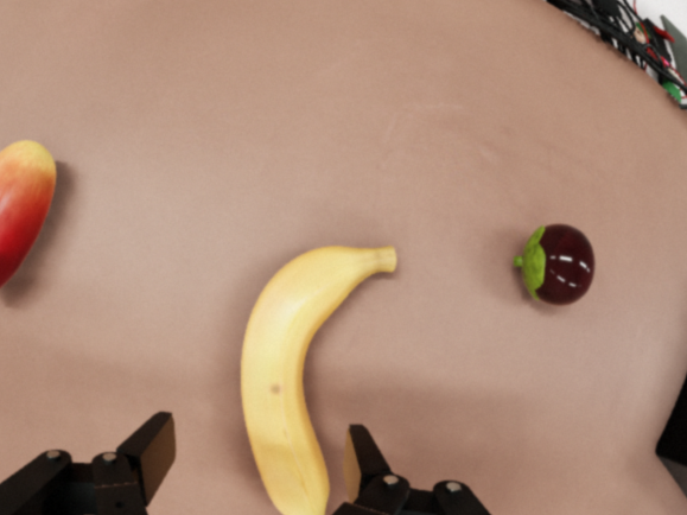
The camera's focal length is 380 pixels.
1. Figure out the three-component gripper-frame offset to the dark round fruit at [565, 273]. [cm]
Right: 19.2 centimeters, up: 6.7 centimeters and forward: 5.8 centimeters
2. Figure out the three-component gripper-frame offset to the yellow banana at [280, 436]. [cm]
Right: 0.6 centimeters, down: 2.8 centimeters and forward: 5.2 centimeters
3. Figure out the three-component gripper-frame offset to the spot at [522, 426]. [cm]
Right: 19.8 centimeters, down: 5.8 centimeters and forward: 9.5 centimeters
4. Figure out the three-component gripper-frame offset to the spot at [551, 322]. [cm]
Right: 22.3 centimeters, up: 2.4 centimeters and forward: 10.9 centimeters
